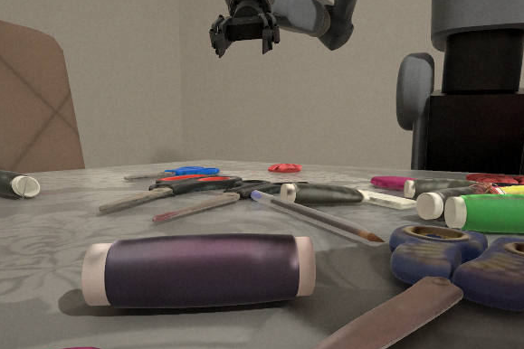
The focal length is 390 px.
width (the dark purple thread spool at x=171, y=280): 1.9 centimeters
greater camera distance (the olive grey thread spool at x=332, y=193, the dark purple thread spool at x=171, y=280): The olive grey thread spool
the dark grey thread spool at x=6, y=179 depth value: 26.9 centimeters
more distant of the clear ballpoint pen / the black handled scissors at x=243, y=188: The black handled scissors
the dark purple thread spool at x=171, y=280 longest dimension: 5.8 centimeters
